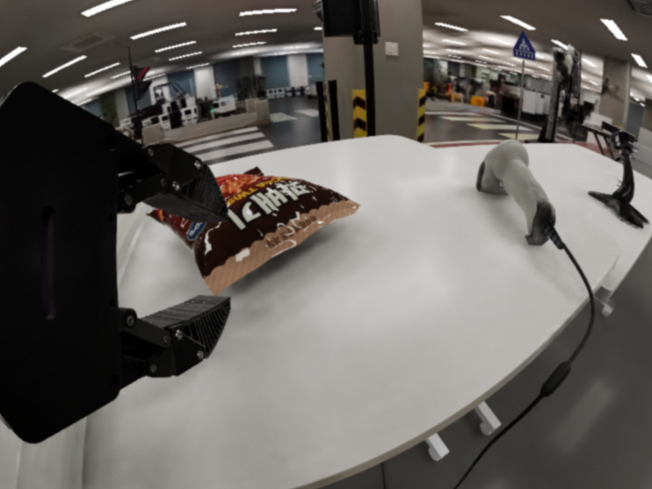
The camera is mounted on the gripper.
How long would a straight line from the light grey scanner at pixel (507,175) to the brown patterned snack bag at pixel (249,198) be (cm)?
29.8
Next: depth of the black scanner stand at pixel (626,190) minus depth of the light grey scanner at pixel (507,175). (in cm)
6.7
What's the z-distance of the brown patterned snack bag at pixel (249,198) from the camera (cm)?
24.2
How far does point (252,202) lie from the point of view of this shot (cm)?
23.7
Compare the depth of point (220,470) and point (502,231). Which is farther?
point (502,231)
